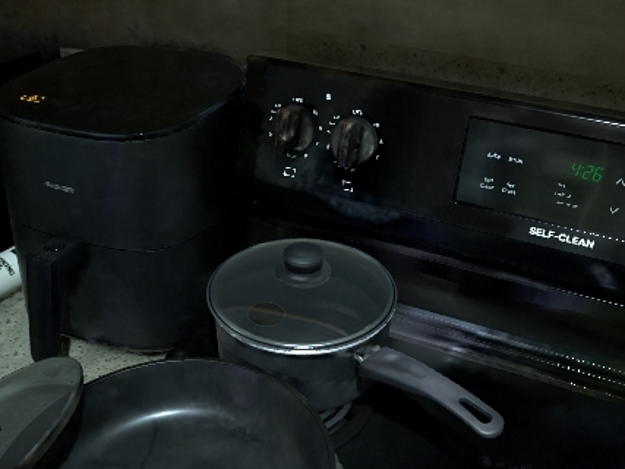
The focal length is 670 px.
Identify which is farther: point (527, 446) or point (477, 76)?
point (477, 76)

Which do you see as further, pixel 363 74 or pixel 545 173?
pixel 363 74

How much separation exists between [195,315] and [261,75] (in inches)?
11.67

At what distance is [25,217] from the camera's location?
2.584 feet

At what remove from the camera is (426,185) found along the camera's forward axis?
0.717 metres

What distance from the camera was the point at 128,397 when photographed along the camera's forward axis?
2.156 feet

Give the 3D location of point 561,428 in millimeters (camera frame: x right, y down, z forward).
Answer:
(257, 200, 684)

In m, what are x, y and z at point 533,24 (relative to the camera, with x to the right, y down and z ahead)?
(0.243, -0.231, 0.721)

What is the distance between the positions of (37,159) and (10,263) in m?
0.247

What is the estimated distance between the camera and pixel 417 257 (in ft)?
2.549

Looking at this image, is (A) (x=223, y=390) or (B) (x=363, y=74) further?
(B) (x=363, y=74)

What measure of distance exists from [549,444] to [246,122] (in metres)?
0.479

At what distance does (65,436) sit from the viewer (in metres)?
0.620

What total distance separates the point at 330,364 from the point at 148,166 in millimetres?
277

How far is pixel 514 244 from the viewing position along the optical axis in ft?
2.288

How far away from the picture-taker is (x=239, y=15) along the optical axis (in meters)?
0.875

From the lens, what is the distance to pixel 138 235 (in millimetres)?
743

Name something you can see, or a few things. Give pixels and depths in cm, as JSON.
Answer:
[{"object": "glass lid", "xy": [293, 315], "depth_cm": 64.1}, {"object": "air fryer", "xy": [173, 305], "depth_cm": 79.7}, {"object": "dark saucepan", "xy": [328, 386], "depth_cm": 65.7}]
